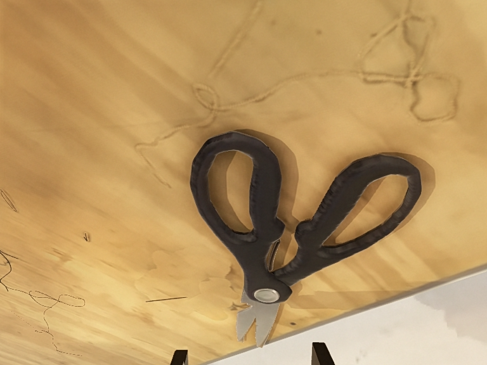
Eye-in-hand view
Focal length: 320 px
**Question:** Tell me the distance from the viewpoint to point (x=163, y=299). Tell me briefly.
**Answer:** 0.237m from the camera.

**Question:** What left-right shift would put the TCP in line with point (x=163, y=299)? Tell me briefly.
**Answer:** Close to 0.063m to the left.

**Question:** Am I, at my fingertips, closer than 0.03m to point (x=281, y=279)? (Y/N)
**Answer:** N.

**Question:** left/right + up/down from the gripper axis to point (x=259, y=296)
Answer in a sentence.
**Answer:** To center point (x=259, y=296) on the tool axis, the gripper moves 0.007m to the right and 0.023m up.

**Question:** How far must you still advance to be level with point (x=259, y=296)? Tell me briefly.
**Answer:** Approximately 0.028m.

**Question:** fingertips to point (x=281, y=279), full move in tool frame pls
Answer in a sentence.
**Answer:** Shift 0.020m to the right, 0.039m up and 0.018m forward.

